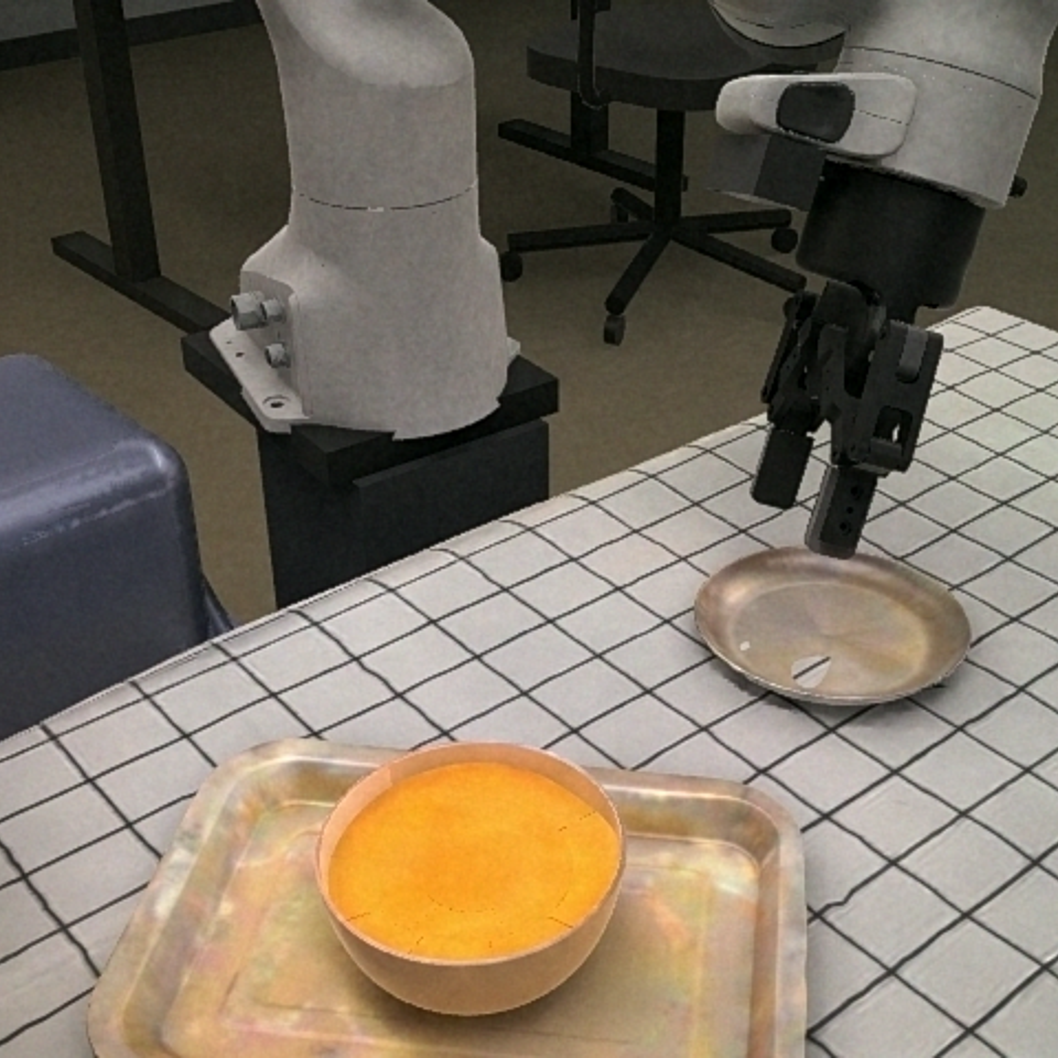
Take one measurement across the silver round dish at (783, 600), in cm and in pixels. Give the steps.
True size ~ 13.9 cm
Edge pixels: (694, 614), (972, 638)
Size in pixels = sqrt((972 - 694)**2 + (638 - 614)**2) = 279 px
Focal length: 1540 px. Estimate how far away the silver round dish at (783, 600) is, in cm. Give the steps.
Distance = focal length * true size / size in pixels = 1540 * 13.9 / 279 = 76.7 cm
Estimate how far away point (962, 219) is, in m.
0.66
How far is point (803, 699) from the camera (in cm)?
73.8
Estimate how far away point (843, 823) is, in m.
0.67
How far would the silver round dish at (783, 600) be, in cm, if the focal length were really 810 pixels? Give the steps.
Distance = focal length * true size / size in pixels = 810 * 13.9 / 279 = 40.4 cm
